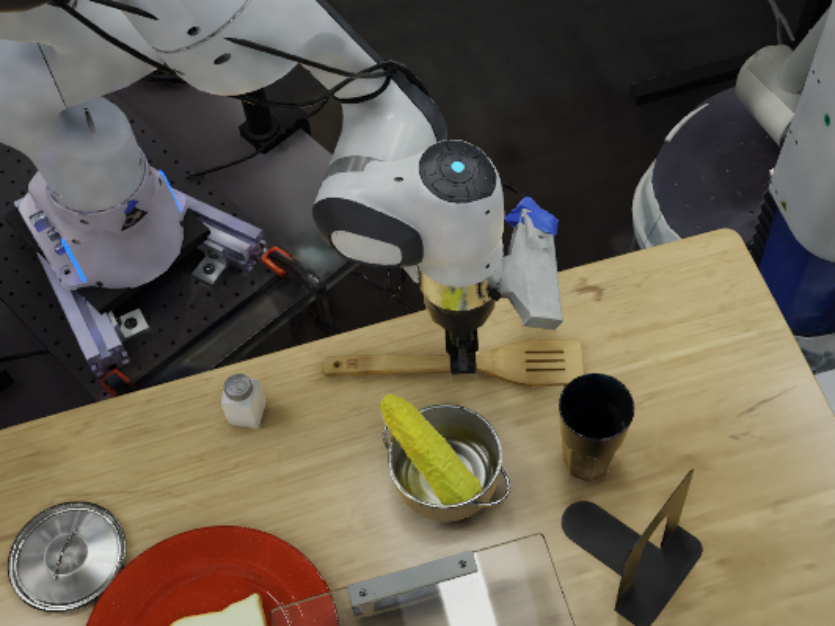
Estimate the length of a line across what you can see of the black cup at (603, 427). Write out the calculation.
Physical size ≈ 7.0 cm
Endpoints: (560, 427), (629, 427)
Size in the image = 629 - 560 = 69 px
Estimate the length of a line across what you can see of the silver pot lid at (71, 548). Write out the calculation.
Physical size ≈ 12.1 cm
Endpoints: (28, 604), (103, 508)
Size in the image = sqrt((103 - 28)^2 + (604 - 508)^2) = 122 px
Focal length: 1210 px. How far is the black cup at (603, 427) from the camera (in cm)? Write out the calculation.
Depth = focal length * physical size / size in the image = 1210 * 7.0 / 69 = 122.8 cm
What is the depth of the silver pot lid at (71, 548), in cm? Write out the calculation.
Depth = focal length * physical size / size in the image = 1210 * 12.1 / 122 = 120.0 cm
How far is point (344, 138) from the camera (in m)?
1.150
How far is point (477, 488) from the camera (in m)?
1.273
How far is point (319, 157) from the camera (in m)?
1.677
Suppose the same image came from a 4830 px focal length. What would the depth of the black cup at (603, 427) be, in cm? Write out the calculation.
Depth = focal length * physical size / size in the image = 4830 * 7.0 / 69 = 490.0 cm
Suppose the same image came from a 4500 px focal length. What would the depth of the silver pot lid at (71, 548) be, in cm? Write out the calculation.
Depth = focal length * physical size / size in the image = 4500 * 12.1 / 122 = 446.3 cm
